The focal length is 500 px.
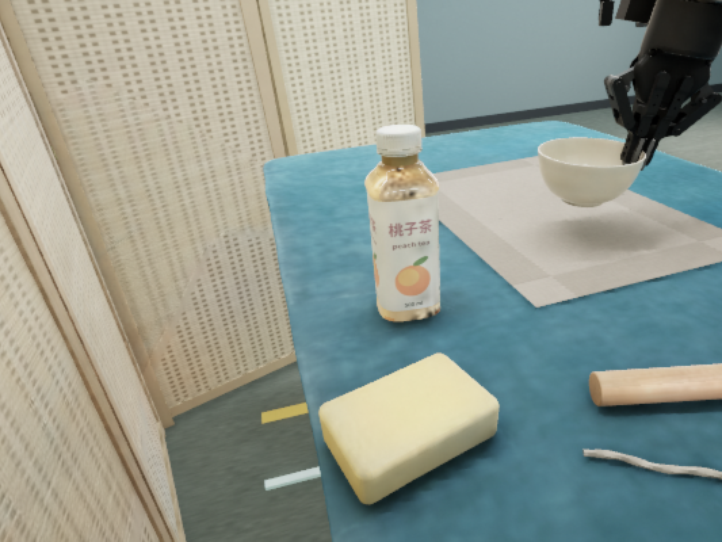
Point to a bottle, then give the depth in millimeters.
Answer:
(402, 186), 424 millimeters

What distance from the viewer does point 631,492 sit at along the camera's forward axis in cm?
30.0

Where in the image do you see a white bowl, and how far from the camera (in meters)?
[575, 183], 0.540 meters

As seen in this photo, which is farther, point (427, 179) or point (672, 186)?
point (672, 186)

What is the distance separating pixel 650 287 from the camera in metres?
0.497

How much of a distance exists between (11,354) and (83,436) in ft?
0.586

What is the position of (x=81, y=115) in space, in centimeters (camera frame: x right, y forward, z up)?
(-57.0, 105.3, 31.8)

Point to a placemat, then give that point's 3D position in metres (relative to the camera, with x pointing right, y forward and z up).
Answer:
(611, 251), at (0.293, 0.568, 0.023)

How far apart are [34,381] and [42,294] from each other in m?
0.113

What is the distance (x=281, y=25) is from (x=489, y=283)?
0.955 m

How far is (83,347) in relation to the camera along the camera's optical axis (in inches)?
28.05

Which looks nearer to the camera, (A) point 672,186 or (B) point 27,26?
(A) point 672,186

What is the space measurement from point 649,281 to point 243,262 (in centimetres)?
106.4

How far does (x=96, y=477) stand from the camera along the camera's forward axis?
679 millimetres

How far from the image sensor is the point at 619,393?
0.349 meters

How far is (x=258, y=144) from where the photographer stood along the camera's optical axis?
4.175 ft

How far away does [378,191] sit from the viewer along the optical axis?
1.402ft

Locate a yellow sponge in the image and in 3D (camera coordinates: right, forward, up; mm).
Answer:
(421, 401), at (42, 342, -90)

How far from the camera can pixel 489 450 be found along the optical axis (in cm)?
34.1

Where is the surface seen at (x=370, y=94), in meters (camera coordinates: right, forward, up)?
(0.028, 1.417, 0.503)

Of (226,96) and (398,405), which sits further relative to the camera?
(226,96)
